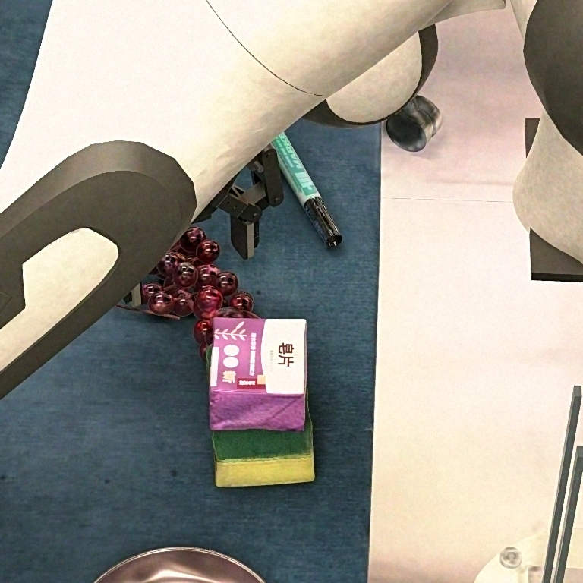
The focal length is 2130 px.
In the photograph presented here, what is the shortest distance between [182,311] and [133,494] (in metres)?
0.16

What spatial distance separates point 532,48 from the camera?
2.538 feet

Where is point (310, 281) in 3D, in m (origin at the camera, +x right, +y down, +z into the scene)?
(0.014, -0.008, 1.583)

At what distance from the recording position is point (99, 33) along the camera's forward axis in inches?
31.66

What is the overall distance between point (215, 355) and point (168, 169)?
63.9 cm

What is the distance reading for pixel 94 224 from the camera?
805 millimetres

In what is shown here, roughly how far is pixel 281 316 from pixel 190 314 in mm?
67

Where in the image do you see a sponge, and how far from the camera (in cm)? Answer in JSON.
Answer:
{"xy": [255, 454], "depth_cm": 143.3}

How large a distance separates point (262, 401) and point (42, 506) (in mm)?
166

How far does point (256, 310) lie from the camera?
5.126 ft

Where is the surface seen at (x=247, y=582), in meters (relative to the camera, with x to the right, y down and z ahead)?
(-0.028, 0.189, 1.383)

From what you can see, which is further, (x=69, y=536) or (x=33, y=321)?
(x=69, y=536)

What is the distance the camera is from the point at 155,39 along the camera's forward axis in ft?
2.61

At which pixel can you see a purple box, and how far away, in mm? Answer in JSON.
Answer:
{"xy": [255, 352], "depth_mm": 1441}

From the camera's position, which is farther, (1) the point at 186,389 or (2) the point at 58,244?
(1) the point at 186,389

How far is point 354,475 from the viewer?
145.9 centimetres

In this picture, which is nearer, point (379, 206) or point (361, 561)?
point (361, 561)

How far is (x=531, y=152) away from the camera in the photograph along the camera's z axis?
1.61 metres

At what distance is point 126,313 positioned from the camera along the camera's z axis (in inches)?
61.37
